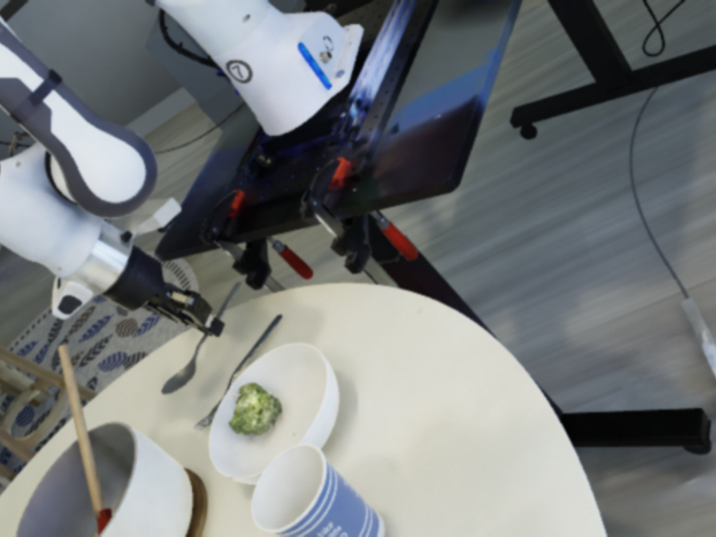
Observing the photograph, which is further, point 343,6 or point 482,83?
point 343,6

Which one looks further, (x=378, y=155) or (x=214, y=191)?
(x=214, y=191)

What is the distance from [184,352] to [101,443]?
244 millimetres

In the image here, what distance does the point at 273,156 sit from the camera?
4.168 feet

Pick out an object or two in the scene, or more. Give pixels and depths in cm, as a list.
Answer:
- wooden spatula [93, 477]: 99.6 cm
- silver utensil [172, 383]: 110.7 cm
- green broccoli [258, 415]: 98.1 cm

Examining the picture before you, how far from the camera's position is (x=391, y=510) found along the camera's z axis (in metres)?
0.816

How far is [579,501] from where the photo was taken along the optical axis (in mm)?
698

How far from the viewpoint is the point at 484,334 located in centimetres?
89.1

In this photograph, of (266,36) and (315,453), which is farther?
(266,36)

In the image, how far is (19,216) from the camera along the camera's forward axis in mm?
914

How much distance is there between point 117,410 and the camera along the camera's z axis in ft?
4.183

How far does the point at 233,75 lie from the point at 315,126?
0.137 meters

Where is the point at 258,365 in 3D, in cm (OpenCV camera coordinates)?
(-12.3, 12.0, 102.4)

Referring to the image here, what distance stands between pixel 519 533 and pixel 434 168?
45.3 centimetres

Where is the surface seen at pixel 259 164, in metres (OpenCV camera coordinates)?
(-0.150, -0.159, 1.266)

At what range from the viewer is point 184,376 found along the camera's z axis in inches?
43.80

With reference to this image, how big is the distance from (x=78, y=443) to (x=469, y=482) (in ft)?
1.710

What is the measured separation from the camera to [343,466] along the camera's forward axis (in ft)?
2.940
